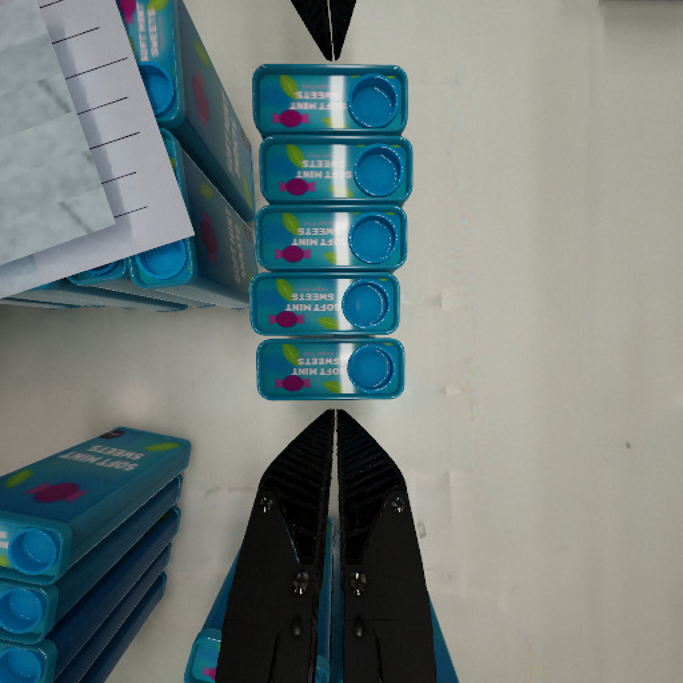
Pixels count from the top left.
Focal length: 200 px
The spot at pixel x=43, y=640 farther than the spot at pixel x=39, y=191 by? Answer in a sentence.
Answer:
The front-to-back separation from the spot at pixel x=39, y=191 back to the spot at pixel x=43, y=640 is 22 millimeters.
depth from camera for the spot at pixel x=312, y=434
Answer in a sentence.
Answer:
Measured from the camera, the spot at pixel x=312, y=434 is 104 millimeters away.
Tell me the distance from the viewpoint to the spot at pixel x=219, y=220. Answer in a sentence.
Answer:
From where the picture was taken, the spot at pixel x=219, y=220 is about 147 millimeters away.
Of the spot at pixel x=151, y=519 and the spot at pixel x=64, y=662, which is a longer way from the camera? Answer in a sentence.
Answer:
Between the spot at pixel x=151, y=519 and the spot at pixel x=64, y=662, the more distant from the lens is the spot at pixel x=151, y=519.
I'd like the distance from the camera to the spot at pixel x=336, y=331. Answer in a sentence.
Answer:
Relative to the camera, the spot at pixel x=336, y=331 sits at a depth of 115 millimeters.
